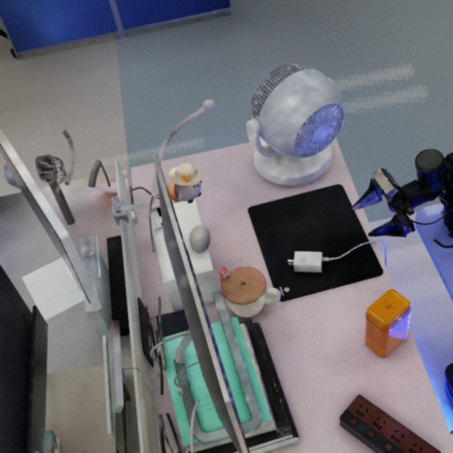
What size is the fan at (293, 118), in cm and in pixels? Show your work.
Physical span ≈ 32.0 cm
Opposite edges: (273, 182), (311, 66)
Span in pixels = √((311 − 273)² + (182 − 66)²) = 122 px
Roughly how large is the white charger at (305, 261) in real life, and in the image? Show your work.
Physical span ≈ 6.6 cm
Opposite edges: (293, 261), (322, 261)
Span in pixels = 322 − 293 = 29 px
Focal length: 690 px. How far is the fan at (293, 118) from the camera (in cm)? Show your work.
Depth = focal length × physical span / span in pixels = 690 × 32.0 / 122 = 181.0 cm
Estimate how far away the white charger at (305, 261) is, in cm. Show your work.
Depth = focal length × physical span / span in pixels = 690 × 6.6 / 29 = 157.0 cm
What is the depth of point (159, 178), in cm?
123.8
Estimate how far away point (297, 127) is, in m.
1.642
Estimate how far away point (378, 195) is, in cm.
159.7
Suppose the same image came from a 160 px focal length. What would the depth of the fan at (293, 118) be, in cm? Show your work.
Depth = focal length × physical span / span in pixels = 160 × 32.0 / 122 = 42.0 cm
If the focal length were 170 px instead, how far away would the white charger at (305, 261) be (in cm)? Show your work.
Depth = focal length × physical span / span in pixels = 170 × 6.6 / 29 = 38.7 cm
